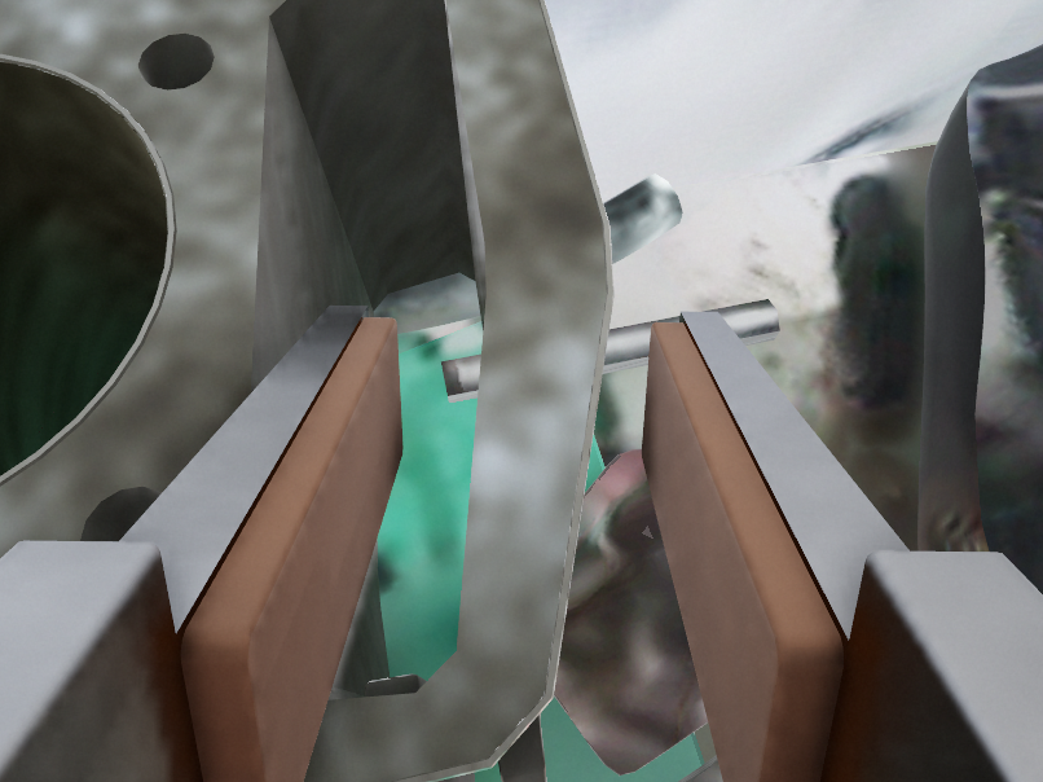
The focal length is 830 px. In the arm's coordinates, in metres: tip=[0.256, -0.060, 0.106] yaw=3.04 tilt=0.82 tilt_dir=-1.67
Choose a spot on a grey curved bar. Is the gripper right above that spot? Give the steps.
Grey curved bar: pixel (629, 219)
Going straight down, the gripper lands at: (524, 537)
Gap right in the image ≈ 0.023 m
Gap up in the image ≈ 0.078 m
Image right, in the arm's axes = (cos(yaw), sin(yaw)) = (cos(3.04), sin(3.04)) = (-0.995, 0.101)
Image up, in the arm's axes = (-sin(yaw), cos(yaw)) = (-0.101, -0.995)
Move = gap right × image right + gap up × image up = 0.023 × (-0.995, 0.101) + 0.078 × (-0.101, -0.995) = (-0.031, -0.075) m
New position = tip + move = (0.256, -0.060) + (-0.031, -0.075) = (0.225, -0.135) m
Length of the move = √((-0.031)² + (-0.075)²) = 0.081 m
Lined up (within 0.02 m)? 0.081 ≥ 0.02, so no
